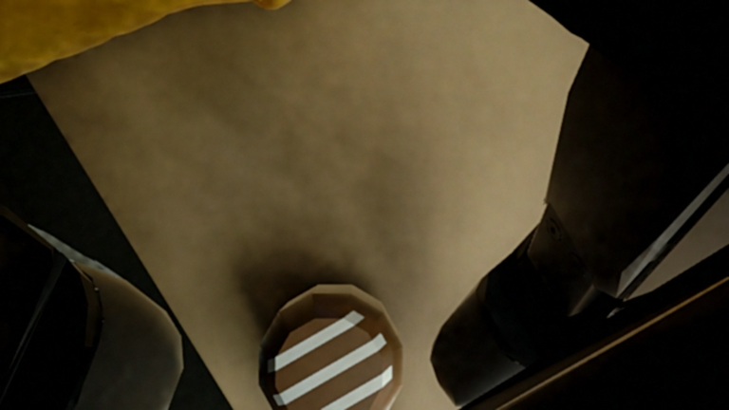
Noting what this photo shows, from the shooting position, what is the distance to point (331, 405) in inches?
3.56

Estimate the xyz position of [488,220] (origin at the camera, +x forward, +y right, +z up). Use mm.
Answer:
(114, 28, -4)

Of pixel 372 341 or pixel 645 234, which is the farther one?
pixel 372 341

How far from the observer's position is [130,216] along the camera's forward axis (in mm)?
114

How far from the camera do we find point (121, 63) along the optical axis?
0.116 m

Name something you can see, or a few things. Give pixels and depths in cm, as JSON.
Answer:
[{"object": "chocolate", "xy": [328, 363], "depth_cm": 9.1}]

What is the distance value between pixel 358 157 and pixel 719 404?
0.100 m

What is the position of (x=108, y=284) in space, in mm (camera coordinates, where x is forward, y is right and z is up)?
(74, -37, -11)

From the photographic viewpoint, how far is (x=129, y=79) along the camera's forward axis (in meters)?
0.116

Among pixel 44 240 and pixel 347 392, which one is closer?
pixel 44 240

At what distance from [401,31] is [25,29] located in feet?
0.238

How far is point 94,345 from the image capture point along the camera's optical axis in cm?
6.6

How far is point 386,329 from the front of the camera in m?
0.094

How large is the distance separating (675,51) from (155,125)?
115 mm

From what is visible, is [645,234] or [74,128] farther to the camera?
[74,128]

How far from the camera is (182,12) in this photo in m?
0.116

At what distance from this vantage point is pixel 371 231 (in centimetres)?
11.4

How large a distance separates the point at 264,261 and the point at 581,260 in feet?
0.245
